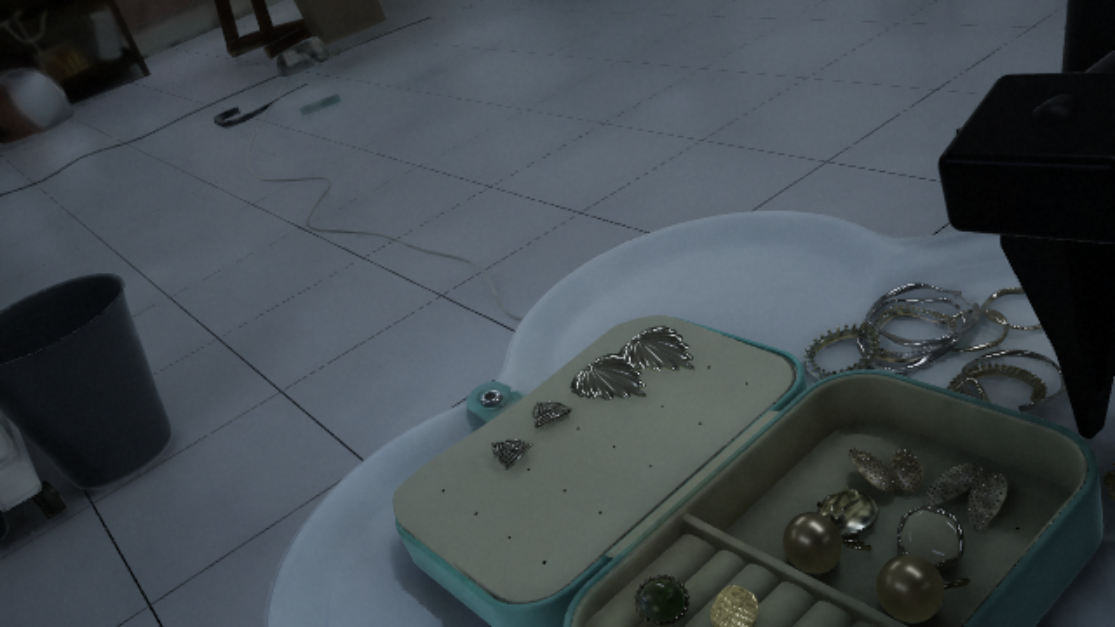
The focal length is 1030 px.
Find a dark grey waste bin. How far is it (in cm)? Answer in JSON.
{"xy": [51, 356], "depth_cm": 132.8}
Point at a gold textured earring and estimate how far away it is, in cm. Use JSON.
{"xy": [741, 605], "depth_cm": 30.8}
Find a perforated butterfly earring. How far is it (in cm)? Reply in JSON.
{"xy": [901, 467], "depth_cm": 36.0}
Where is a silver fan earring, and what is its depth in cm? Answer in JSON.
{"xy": [659, 342], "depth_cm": 44.7}
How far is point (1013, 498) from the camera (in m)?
0.340
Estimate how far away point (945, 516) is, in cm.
32.8
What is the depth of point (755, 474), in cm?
37.3
